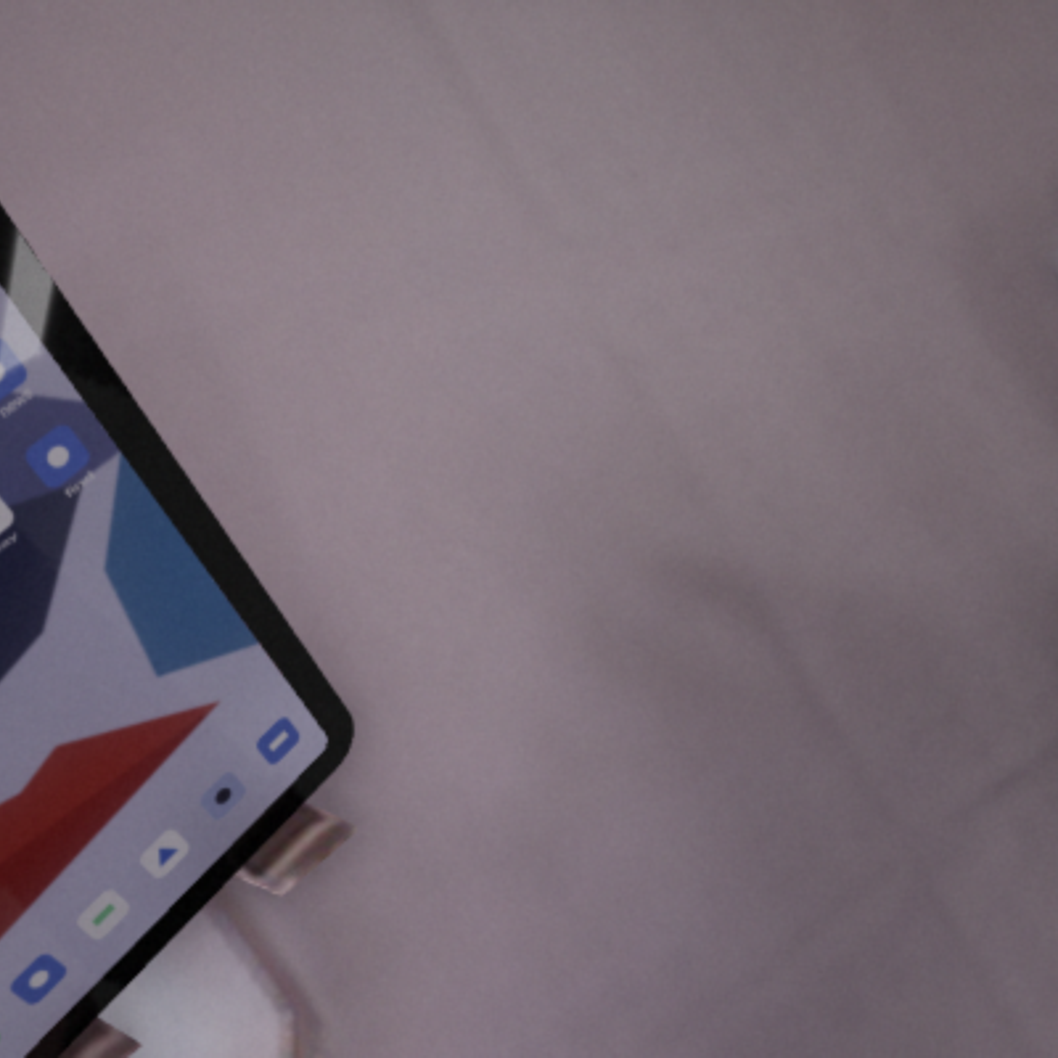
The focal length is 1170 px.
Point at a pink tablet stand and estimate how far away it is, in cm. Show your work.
Location: (308, 834)
Opposite edges: (262, 885), (332, 815)
Size in the image = sqrt((332 - 262)^2 + (885 - 815)^2) = 99 px
Actual size: about 2.5 cm
Distance = focal length * actual size / size in the image = 1170 * 2.5 / 99 = 29.5 cm
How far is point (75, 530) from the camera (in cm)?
24.8
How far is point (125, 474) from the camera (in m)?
0.253
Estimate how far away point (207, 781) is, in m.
0.295
